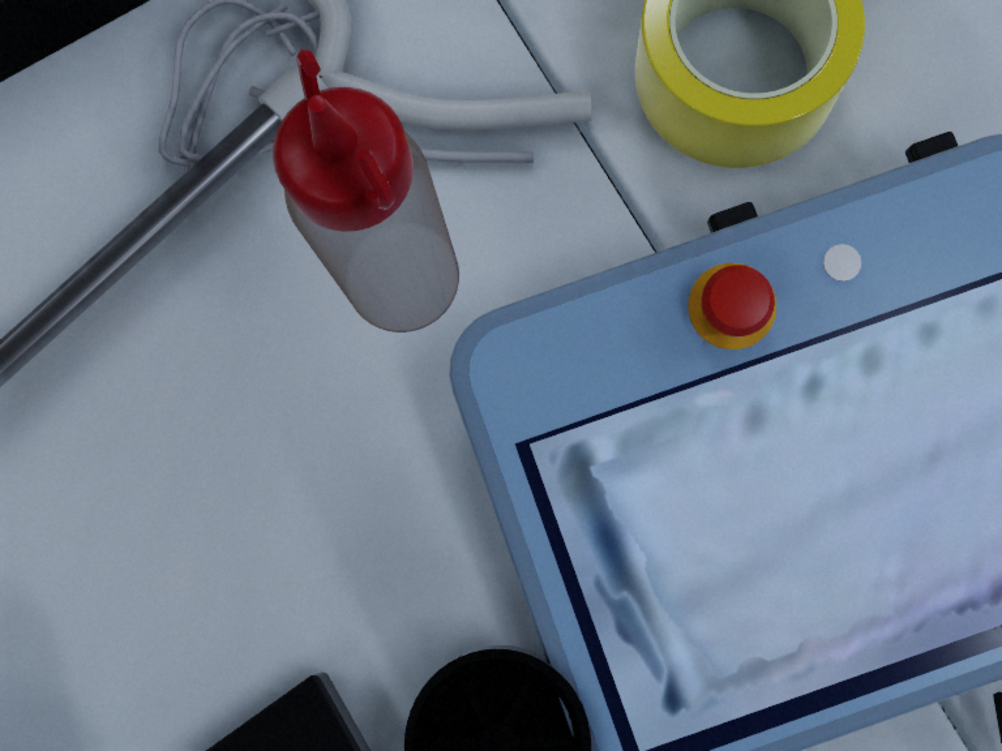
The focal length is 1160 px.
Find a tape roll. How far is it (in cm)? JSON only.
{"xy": [831, 47], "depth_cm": 53.9}
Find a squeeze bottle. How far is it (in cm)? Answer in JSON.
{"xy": [410, 267], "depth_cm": 48.6}
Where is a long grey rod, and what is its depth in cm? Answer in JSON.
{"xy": [29, 340], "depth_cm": 56.7}
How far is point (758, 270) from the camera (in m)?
0.529
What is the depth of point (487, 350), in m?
0.528
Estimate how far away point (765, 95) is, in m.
0.537
